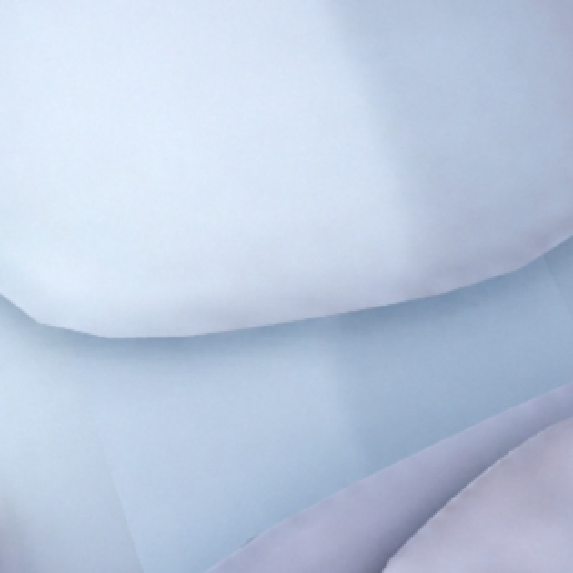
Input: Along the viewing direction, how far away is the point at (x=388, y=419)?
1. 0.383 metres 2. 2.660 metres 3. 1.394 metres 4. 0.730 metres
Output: 1
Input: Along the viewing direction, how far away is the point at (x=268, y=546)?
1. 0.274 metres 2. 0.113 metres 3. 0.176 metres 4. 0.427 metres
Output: 1
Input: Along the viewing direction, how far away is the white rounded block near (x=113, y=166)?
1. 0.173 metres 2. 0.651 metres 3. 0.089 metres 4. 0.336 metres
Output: 4
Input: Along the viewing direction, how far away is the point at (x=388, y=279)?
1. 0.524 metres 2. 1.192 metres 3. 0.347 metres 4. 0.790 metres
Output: 3
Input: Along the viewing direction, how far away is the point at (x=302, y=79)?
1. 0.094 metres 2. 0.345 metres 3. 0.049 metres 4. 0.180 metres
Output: 2
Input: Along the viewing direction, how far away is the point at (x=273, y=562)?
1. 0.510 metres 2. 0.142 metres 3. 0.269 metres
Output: 3
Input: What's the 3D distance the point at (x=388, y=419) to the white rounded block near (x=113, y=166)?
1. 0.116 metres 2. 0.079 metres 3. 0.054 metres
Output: 1
